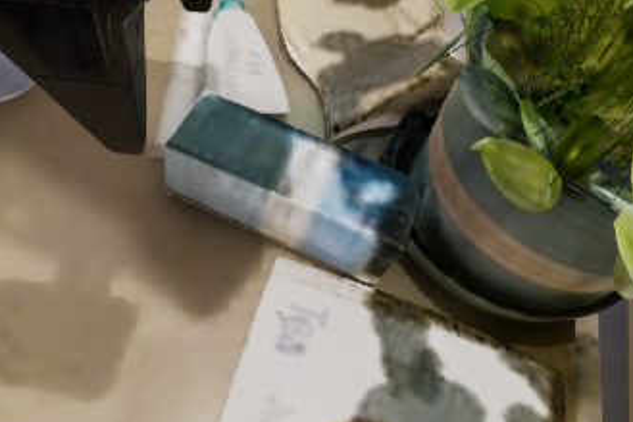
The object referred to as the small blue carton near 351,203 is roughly 0.12 m long.
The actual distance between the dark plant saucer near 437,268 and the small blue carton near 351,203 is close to 0.06 m.
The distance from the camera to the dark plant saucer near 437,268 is 0.27 m.
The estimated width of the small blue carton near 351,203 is 0.06 m.
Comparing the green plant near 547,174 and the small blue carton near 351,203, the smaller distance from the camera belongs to the green plant.
